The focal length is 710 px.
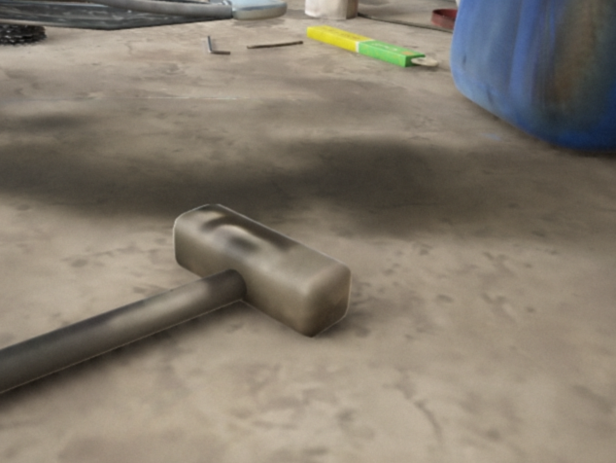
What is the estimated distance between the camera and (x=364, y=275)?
0.481 meters

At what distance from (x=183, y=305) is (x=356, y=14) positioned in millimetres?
1010

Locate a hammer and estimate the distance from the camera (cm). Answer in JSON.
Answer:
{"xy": [226, 242], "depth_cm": 43.5}

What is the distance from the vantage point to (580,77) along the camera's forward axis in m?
0.678

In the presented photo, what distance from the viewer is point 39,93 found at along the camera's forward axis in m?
0.779

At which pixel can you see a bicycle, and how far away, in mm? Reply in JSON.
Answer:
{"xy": [170, 9], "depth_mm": 711}

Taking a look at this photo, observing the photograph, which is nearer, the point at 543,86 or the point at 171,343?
the point at 171,343

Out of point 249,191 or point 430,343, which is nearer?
point 430,343

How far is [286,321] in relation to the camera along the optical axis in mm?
416

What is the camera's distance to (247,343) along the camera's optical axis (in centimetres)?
40.4

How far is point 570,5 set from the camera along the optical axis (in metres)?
0.666

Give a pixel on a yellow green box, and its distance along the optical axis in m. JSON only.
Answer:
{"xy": [365, 43], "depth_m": 1.047}

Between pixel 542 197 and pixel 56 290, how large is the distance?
0.408 m

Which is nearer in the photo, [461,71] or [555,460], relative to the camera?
[555,460]

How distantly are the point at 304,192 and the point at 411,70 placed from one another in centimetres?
46.0

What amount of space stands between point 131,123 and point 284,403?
0.438 meters

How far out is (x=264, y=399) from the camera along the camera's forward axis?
36.3 centimetres

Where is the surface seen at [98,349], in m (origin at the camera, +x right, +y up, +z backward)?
(-0.110, -0.062, -0.374)

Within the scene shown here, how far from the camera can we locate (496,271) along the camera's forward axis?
1.638 feet

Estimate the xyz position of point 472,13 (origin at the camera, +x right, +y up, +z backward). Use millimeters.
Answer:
(190, 251, -824)
